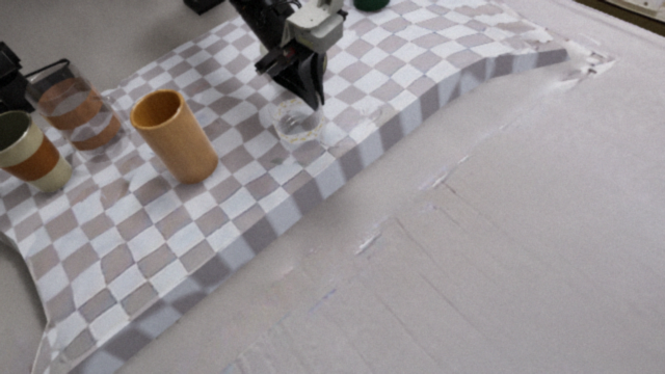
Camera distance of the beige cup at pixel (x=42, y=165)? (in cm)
roughly 60.0 cm

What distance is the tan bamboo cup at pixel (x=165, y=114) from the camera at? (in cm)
roughly 58.0 cm

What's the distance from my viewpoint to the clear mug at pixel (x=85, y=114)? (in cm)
roughly 59.6 cm

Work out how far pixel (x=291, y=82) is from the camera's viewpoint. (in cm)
roughly 56.4 cm

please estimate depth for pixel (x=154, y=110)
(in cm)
roughly 56.6 cm

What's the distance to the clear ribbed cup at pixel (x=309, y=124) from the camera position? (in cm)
roughly 56.6 cm

